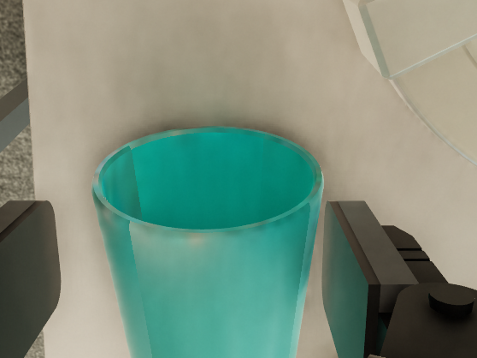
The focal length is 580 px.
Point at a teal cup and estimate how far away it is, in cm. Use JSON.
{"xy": [201, 288], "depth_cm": 9.0}
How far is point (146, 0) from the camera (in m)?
0.111
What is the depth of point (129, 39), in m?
0.114
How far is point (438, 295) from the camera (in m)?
0.066
